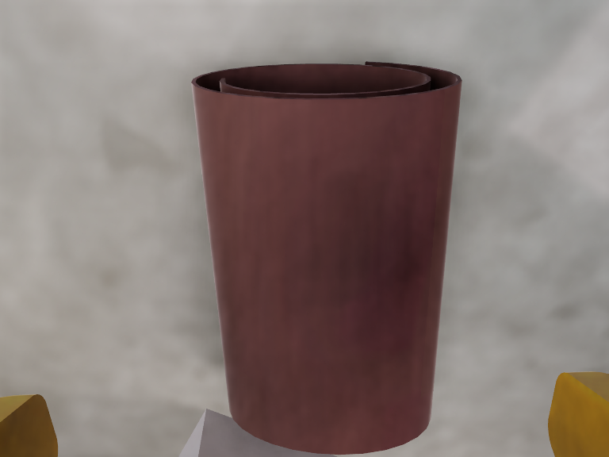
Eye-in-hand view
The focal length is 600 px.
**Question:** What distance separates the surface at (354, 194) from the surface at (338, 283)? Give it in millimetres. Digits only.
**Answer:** 20

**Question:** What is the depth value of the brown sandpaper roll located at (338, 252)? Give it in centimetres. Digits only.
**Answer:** 11.6

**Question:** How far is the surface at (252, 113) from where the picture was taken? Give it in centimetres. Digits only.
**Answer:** 10.7

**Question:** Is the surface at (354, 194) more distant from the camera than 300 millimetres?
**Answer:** No

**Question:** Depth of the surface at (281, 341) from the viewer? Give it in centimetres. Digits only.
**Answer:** 12.9

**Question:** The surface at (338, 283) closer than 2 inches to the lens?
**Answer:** No

